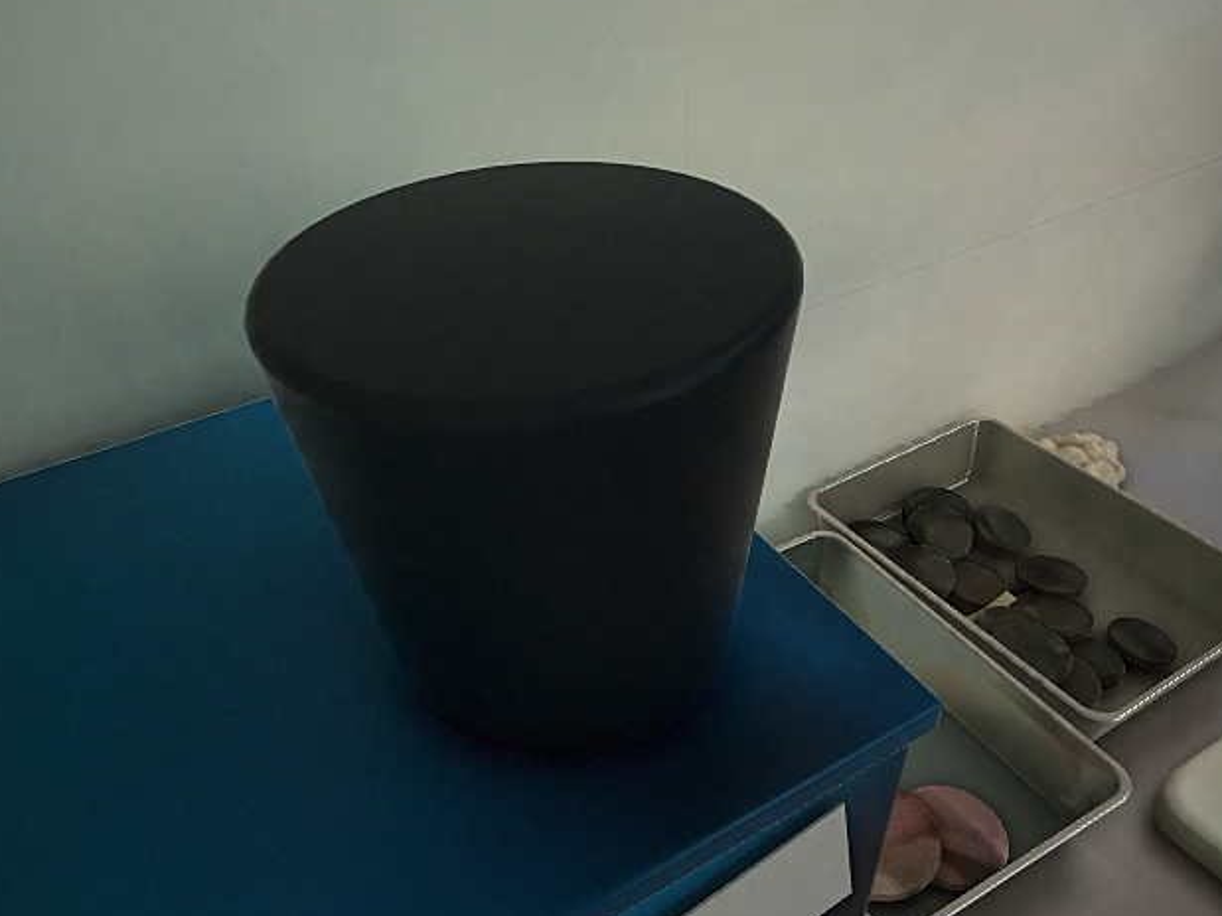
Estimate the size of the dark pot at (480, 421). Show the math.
Actual span ≈ 16.3 cm
Edges: (464, 169), (705, 688)
Apparent span = √((705 - 464)² + (688 - 169)²) = 572 px
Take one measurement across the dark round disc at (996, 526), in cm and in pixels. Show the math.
Actual span ≈ 4.9 cm
Edges: (971, 514), (1030, 544)
Apparent span = √((1030 - 971)² + (544 - 514)²) = 66 px
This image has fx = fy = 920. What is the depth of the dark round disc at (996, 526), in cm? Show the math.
Depth = focal length × actual span / apparent span = 920 × 4.9 / 66 = 68.3 cm
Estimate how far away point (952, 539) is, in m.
0.706
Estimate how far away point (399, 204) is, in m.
0.254
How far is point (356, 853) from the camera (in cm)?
24.4
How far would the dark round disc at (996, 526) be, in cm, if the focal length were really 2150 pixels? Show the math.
Depth = focal length × actual span / apparent span = 2150 × 4.9 / 66 = 159.6 cm
